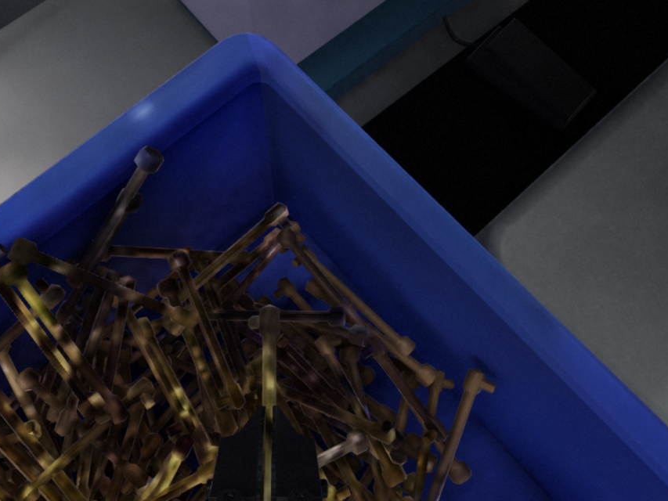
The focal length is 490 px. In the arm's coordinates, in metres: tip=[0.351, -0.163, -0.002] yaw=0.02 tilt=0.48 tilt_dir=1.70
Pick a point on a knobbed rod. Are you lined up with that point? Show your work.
Knobbed rod: pixel (353, 445)
Where the gripper would land: (278, 402)
Offset right in the image: about 0.037 m
Offset up in the image: about -0.020 m
Image right, in the arm's axes = (cos(yaw), sin(yaw)) = (cos(0.02), sin(0.02)) = (1.000, 0.020)
Image up, in the arm's axes = (-sin(yaw), cos(yaw)) = (-0.020, 1.000)
Move = offset right * image right + offset up * image up = 0.037 * (1.000, 0.020) + (-0.020) * (-0.020, 1.000) = (0.037, -0.019) m
Goal = tip + move = (0.351, -0.163) + (0.037, -0.019) = (0.388, -0.182) m
Length of the move = sqrt(0.037^2 + (-0.019)^2) = 0.042 m
Lined up (within 0.02 m)? 0.042 >= 0.02, so no
